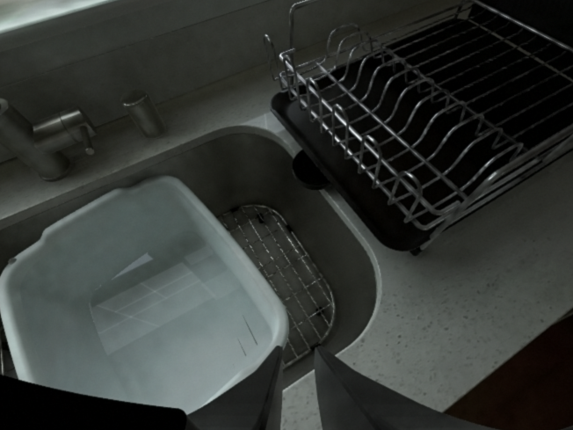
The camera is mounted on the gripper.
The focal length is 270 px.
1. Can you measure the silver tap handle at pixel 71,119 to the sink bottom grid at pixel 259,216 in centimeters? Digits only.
37.9
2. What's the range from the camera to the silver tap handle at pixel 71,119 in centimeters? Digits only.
40.3
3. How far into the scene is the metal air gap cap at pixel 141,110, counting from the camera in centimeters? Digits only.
43.6
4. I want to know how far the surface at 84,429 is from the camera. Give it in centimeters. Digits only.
1.7
